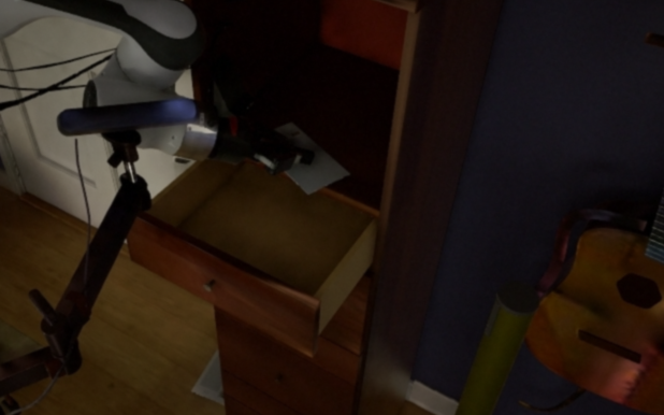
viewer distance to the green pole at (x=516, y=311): 1.05 meters.
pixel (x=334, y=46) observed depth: 1.38 meters.
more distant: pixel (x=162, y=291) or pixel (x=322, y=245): Pixel (x=162, y=291).
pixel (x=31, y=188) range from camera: 2.57 meters.
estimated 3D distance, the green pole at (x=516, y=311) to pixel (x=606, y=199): 0.39 meters.
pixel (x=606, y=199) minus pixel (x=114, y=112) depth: 0.46 meters.
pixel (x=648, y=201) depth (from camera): 1.26 meters.
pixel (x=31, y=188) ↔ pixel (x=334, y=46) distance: 1.67 meters.
